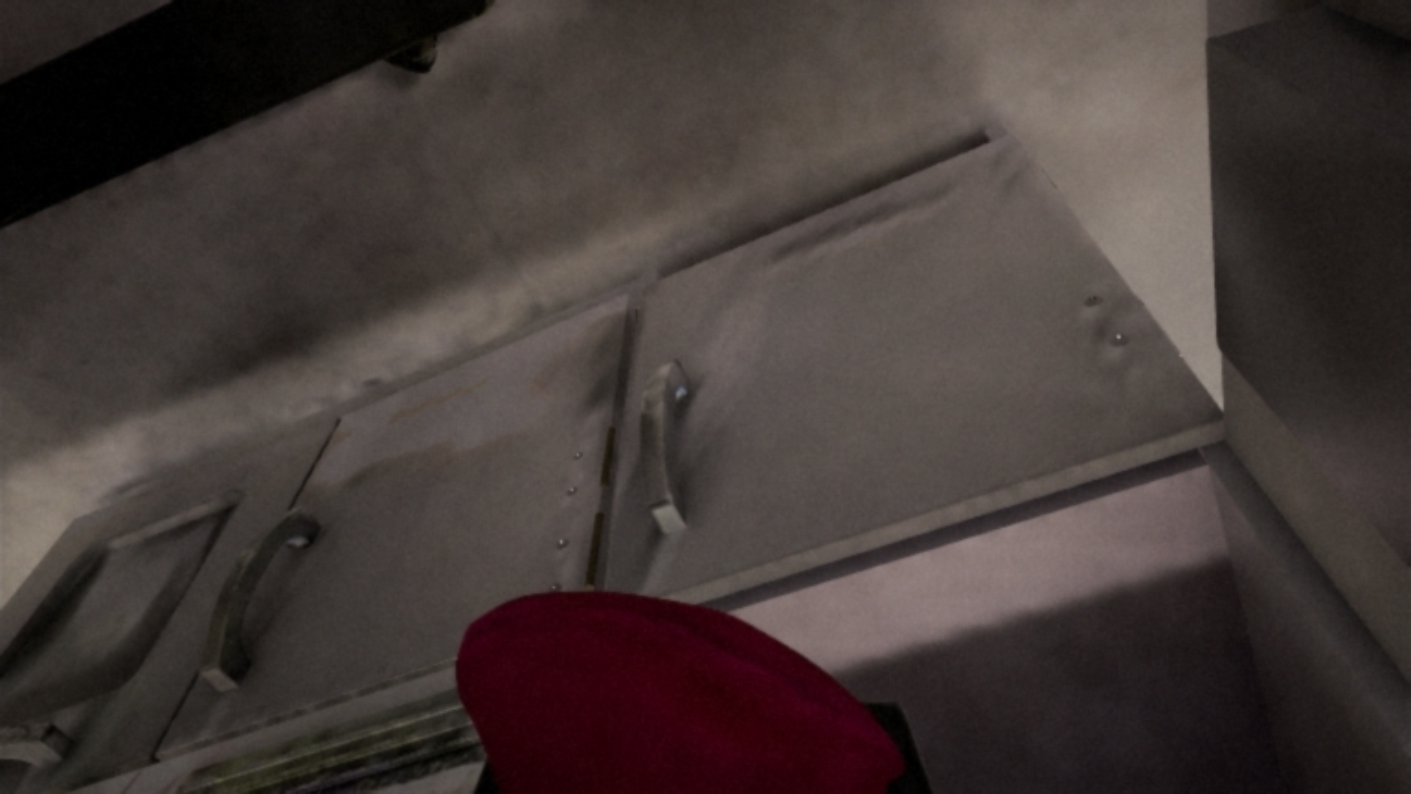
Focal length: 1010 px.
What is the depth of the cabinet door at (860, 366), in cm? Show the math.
Physical size: about 25.1 cm
Endpoints: (623, 441), (1127, 283)
Apparent size = sqrt((1127 - 623)^2 + (441 - 283)^2) = 528 px
Depth = focal length * physical size / apparent size = 1010 * 25.1 / 528 = 48.0 cm
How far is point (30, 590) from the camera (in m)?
0.71
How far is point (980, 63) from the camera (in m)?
0.63
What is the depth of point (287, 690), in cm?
47.7
